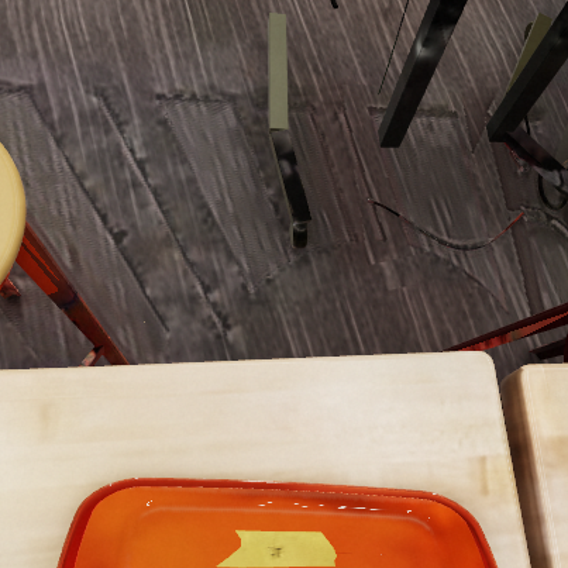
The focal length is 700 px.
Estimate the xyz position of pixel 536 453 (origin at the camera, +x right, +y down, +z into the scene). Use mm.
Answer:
(175, 118, 466)

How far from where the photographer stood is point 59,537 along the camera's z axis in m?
0.417

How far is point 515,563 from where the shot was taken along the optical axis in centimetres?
43.7

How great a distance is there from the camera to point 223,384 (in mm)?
460

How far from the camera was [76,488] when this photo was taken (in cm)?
42.7

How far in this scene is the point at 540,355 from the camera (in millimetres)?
1503

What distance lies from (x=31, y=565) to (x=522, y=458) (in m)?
0.322

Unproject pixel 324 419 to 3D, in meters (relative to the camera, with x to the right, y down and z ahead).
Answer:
(0.028, 0.090, 0.458)

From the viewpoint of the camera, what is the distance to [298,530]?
15.52 inches

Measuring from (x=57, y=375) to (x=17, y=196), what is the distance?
0.435 meters

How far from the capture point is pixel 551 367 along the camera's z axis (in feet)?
1.609

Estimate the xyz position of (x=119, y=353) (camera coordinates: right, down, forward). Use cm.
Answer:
(-29.9, 12.8, 131.3)

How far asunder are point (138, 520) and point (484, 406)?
238 millimetres

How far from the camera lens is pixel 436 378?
0.477 m

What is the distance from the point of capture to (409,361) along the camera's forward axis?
479mm
